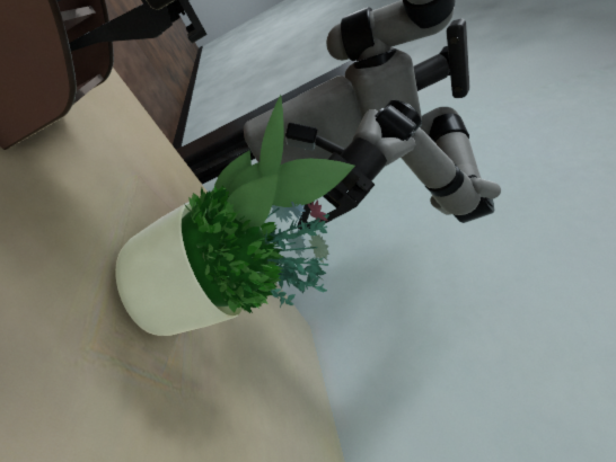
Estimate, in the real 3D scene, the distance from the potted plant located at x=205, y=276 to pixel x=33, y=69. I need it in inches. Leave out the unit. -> 7.5
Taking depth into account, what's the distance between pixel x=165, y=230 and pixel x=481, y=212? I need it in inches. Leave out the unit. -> 24.3
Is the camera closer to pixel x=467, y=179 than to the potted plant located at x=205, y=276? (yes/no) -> No
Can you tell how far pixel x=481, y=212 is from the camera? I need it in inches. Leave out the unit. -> 26.2
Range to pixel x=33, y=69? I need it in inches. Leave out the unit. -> 7.0
